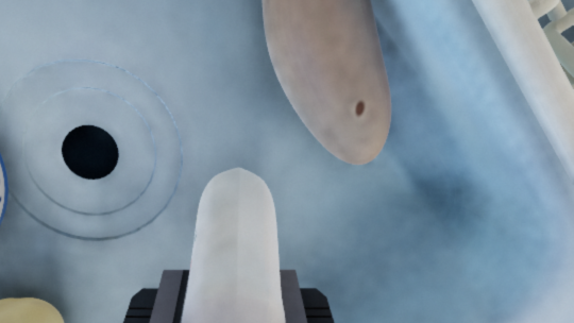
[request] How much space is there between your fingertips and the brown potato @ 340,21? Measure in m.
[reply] 0.079 metres
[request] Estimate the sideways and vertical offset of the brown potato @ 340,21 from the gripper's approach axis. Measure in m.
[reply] right by 0.028 metres and up by 0.069 metres
